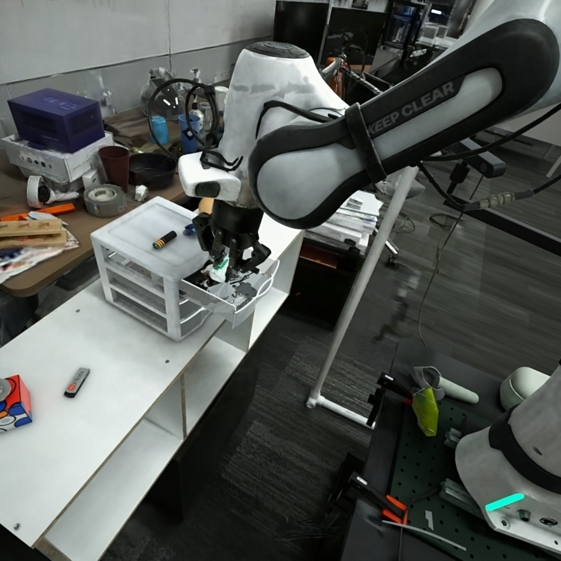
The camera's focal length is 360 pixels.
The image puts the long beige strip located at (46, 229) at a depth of 94.6 centimetres.
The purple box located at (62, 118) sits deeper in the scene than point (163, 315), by 29.6 centimetres.
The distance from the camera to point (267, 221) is 107.6 centimetres.
